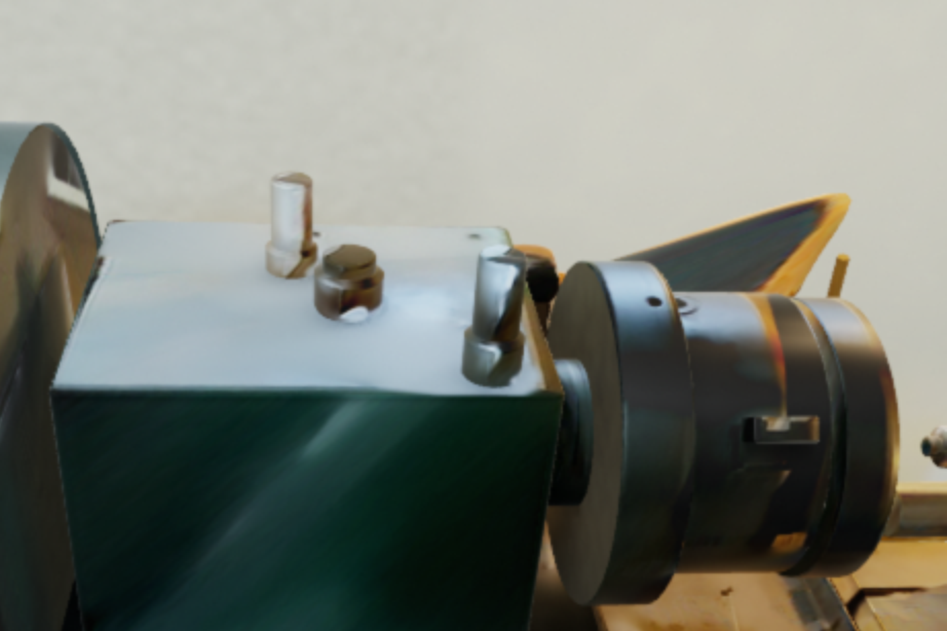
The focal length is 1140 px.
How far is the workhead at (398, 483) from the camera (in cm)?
59.3
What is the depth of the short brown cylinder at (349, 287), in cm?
57.7
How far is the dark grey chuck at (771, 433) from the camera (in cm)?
58.5
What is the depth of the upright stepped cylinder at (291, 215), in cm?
59.1
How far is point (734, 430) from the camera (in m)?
0.577
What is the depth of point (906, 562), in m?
0.905
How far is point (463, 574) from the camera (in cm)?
57.6
